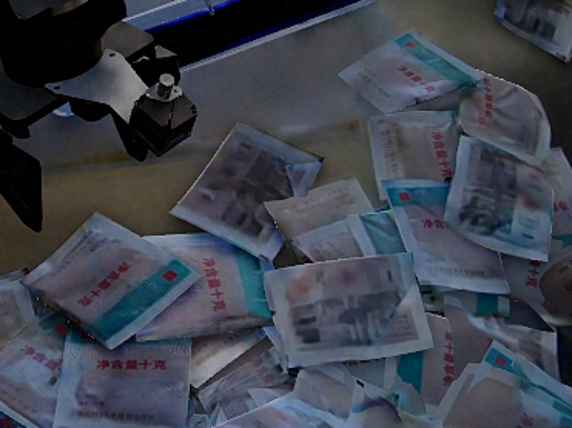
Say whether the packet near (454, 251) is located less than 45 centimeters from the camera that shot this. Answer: nope
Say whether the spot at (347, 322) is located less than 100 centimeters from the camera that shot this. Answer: yep
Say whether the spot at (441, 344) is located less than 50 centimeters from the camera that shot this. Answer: nope
